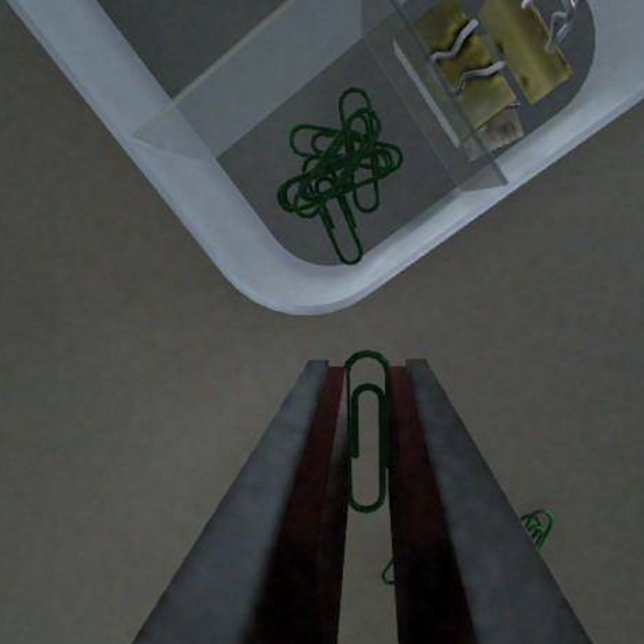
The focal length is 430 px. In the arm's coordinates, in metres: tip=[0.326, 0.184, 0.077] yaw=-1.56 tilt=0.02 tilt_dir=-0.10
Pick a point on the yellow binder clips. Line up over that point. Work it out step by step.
Yellow binder clips: pixel (511, 18)
Where the gripper would land: (368, 343)
Error right in the picture ≈ 0.033 m
Error up in the picture ≈ 0.079 m
Picture right, in the arm's axes = (cos(yaw), sin(yaw)) = (cos(-1.56), sin(-1.56)) = (0.011, -1.000)
Picture up, in the arm's axes = (-sin(yaw), cos(yaw)) = (1.000, 0.011)
Move = error right × picture right + error up × picture up = 0.033 × (0.011, -1.000) + 0.079 × (1.000, 0.011) = (0.079, -0.032) m
Target = tip + move = (0.326, 0.184) + (0.079, -0.032) = (0.405, 0.152) m
Length of the move = √(0.079² + (-0.032)²) = 0.085 m
Lined up already (within 0.02 m)? 0.085 ≥ 0.02, so no
